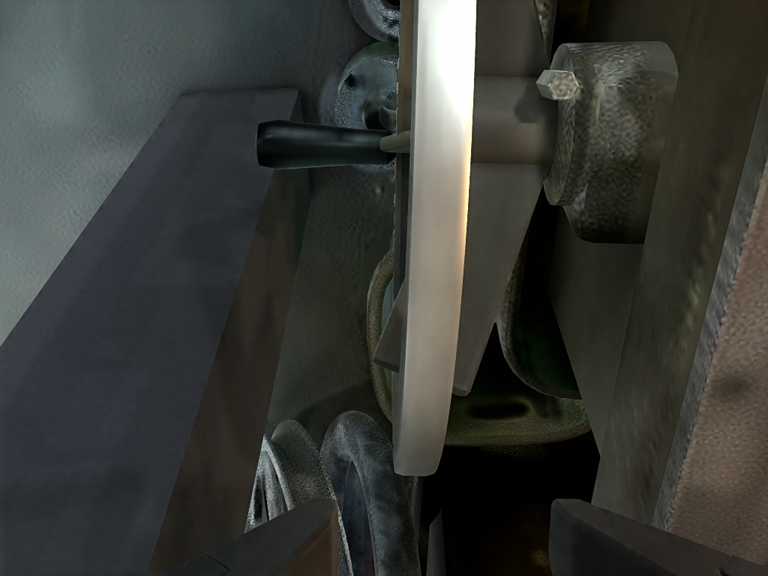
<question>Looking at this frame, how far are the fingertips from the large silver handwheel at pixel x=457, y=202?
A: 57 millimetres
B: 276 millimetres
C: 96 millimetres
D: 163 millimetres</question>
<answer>C</answer>
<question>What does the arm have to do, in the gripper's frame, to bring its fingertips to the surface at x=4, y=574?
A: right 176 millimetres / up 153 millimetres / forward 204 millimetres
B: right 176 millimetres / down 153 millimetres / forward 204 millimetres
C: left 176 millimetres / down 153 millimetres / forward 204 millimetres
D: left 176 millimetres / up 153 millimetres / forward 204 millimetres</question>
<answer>C</answer>
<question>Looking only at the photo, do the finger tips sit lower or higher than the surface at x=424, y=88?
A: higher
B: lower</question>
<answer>B</answer>
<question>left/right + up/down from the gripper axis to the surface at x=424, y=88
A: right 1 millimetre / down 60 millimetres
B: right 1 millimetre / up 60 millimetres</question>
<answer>B</answer>
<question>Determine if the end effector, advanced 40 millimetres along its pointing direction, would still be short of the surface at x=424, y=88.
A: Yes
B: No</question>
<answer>A</answer>
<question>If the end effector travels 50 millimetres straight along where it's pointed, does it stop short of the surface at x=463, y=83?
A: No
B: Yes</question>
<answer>B</answer>
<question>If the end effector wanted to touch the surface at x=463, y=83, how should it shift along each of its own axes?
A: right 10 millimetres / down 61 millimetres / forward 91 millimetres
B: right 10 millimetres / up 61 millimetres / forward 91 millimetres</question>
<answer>B</answer>
